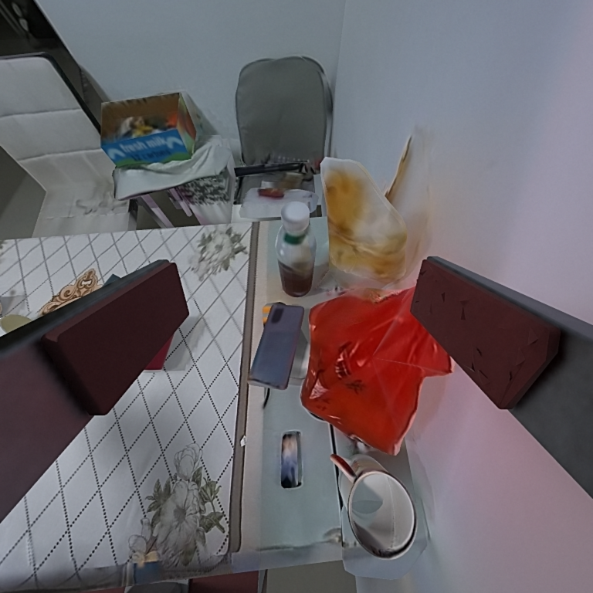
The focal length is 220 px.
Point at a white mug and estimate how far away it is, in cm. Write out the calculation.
Position in the image: (396, 538)
Endpoints: (347, 511), (409, 492)
Apparent size = √((409 − 347)² + (511 − 492)²) = 65 px
Real size ≈ 8.9 cm
Depth = focal length × real size ÷ apparent size = 220 × 8.9 ÷ 65 = 30.1 cm
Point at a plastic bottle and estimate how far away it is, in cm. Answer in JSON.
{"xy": [289, 250], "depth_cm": 35.7}
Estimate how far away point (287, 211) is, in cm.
31.8
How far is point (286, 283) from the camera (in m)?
0.47
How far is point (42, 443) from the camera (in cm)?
3.8
